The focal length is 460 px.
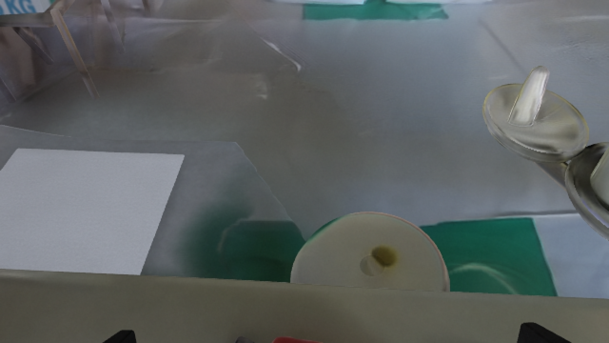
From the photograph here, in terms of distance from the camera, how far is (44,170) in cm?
112.0

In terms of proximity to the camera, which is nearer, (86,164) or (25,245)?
(25,245)

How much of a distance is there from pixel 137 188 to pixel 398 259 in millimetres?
715

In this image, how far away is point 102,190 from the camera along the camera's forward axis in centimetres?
107.0

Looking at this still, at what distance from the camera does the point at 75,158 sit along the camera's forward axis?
114.9 centimetres

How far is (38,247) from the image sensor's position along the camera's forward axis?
956 millimetres

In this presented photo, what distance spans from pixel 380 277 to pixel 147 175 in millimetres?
731

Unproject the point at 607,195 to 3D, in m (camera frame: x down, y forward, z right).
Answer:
(0.020, 0.386, 0.253)

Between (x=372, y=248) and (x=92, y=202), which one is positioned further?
(x=92, y=202)

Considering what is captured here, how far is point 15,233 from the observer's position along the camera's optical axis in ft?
3.22

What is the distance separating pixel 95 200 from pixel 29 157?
0.26m

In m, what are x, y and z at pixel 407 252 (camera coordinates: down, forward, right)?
(0.100, 0.576, 0.128)

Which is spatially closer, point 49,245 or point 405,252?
point 405,252

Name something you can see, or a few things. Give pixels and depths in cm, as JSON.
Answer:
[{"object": "thread spool holder", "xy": [523, 103], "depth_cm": 46.7}]

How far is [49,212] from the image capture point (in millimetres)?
1021

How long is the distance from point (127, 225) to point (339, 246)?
0.59 metres

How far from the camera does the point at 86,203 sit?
3.415ft

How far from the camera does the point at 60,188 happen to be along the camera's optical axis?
1.08m
